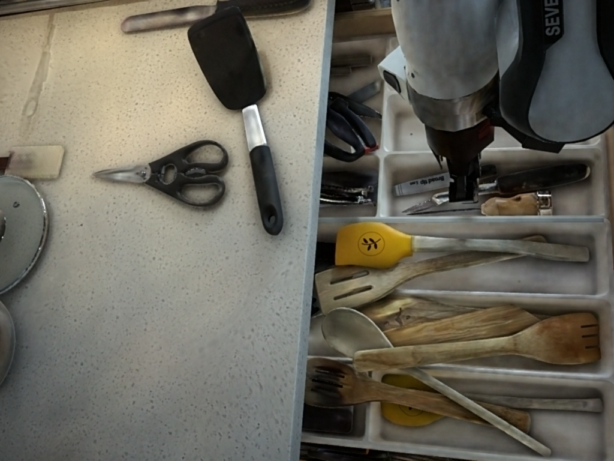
What depth would a depth sensor at the camera report for the wooden turner seen at [570, 344]?
(A) 70.3 cm
(B) 134.7 cm
Answer: (A) 70.3 cm
Find the distance between the yellow spatula seen at [353, 244] and the camera.
(A) 41.6 cm
(B) 258.4 cm
(C) 140.6 cm
(D) 76.5 cm
Answer: (D) 76.5 cm
how far away is the black scissors seen at [157, 181] from the camera in this shot
(A) 75.7 cm
(B) 163.8 cm
Answer: (A) 75.7 cm
How far would I have to move to get from the wooden turner seen at [570, 344] to the spot at pixel [18, 337] in a straight line?
(A) 68.2 cm
(B) 33.7 cm
(C) 279.6 cm
(D) 138.1 cm
Answer: (A) 68.2 cm
How far is the brown slotted wooden utensil seen at [372, 388] from the yellow spatula seen at [353, 244]?
(A) 8.3 cm
(B) 18.1 cm
Answer: (B) 18.1 cm
